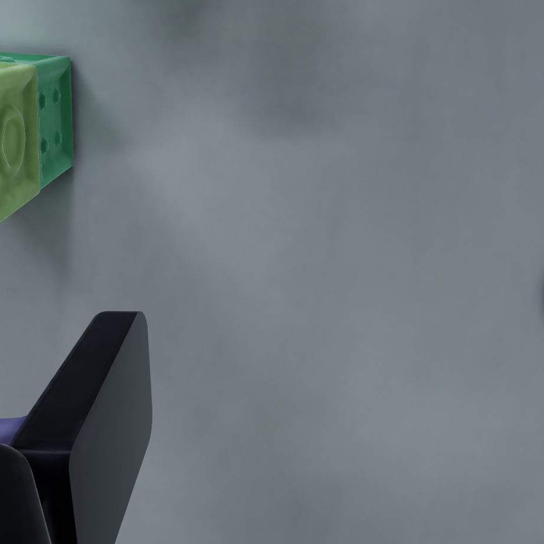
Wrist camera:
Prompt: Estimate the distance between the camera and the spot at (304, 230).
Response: 13.8 in

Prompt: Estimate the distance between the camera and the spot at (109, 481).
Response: 3.3 in

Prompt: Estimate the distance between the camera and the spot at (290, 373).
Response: 15.0 in

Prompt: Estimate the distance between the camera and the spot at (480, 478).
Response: 15.9 in

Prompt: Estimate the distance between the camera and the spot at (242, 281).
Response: 14.2 in

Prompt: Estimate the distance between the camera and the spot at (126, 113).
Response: 13.0 in

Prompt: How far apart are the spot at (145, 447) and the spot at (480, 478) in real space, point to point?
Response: 13.6 in

